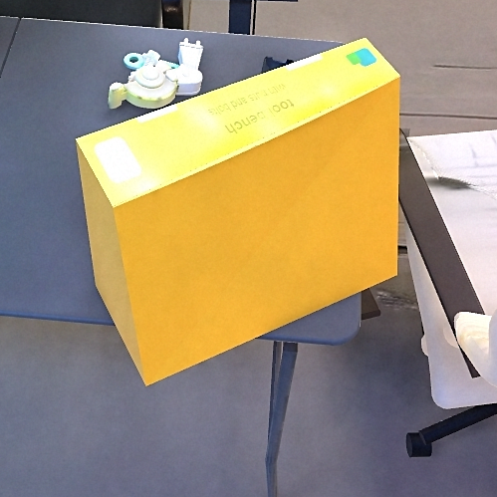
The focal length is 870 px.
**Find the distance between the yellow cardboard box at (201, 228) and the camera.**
40 inches

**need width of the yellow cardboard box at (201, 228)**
16 inches

